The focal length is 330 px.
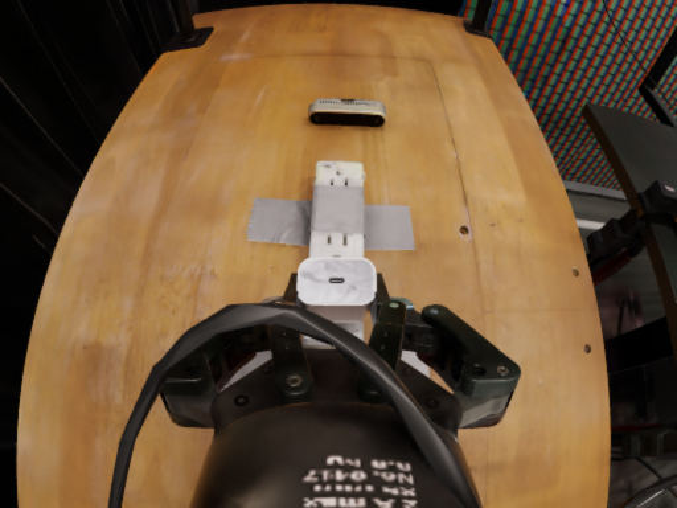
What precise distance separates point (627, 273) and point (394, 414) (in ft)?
5.44

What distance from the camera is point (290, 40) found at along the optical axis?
17.62 inches

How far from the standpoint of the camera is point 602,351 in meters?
0.24

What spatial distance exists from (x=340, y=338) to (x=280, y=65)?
1.509 ft

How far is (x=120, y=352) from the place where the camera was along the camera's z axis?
0.24 m

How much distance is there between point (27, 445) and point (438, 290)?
1.458 feet

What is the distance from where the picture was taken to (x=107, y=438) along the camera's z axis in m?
0.20

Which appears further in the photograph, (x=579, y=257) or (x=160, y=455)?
(x=579, y=257)

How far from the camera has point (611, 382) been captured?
35.06 inches

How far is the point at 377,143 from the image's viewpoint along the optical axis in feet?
1.12

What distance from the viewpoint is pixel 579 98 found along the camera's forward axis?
2.558ft

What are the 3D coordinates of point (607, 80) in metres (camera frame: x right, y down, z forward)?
(0.848, -0.548, 0.689)

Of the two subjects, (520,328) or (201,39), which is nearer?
(520,328)

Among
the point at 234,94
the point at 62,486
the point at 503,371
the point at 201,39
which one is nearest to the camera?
the point at 503,371

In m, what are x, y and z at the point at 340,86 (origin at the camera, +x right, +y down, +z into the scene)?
(0.003, -0.216, 0.389)

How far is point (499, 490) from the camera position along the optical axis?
0.20 metres

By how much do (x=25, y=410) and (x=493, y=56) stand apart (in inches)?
31.97

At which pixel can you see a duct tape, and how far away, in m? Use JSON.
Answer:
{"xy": [306, 216], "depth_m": 0.296}
